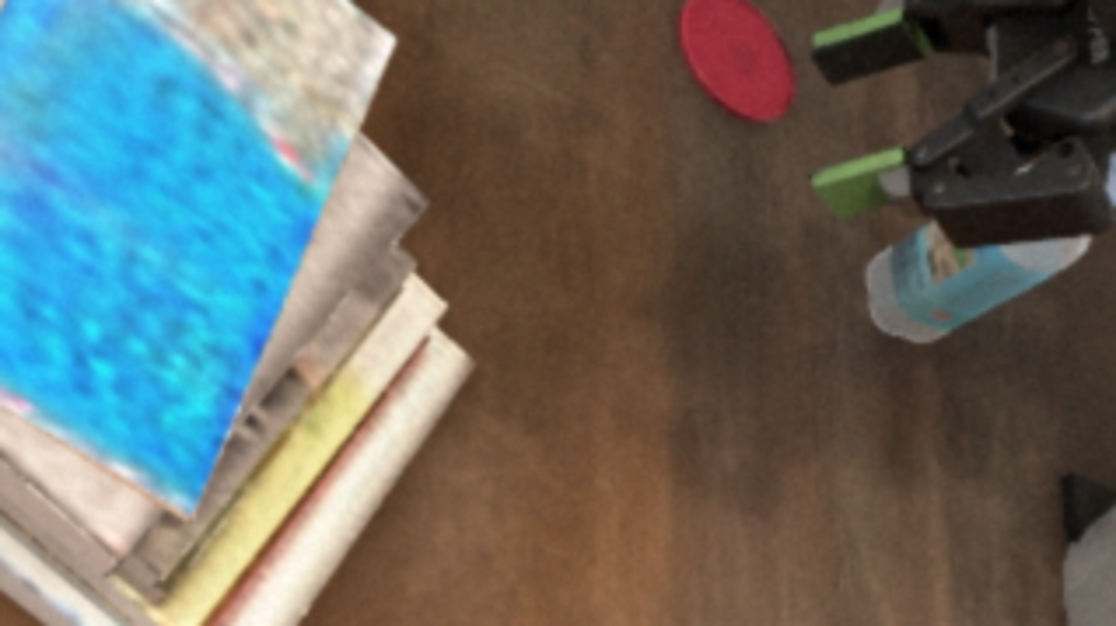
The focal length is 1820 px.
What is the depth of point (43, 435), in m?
0.670
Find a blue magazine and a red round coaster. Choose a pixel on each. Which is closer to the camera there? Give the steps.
Blue magazine: pixel (180, 82), depth ~ 75.5 cm
Red round coaster: pixel (746, 61), depth ~ 111.9 cm
Depths: 75.5 < 111.9
Answer: blue magazine
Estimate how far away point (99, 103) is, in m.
0.729
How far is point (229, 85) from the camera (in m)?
0.770
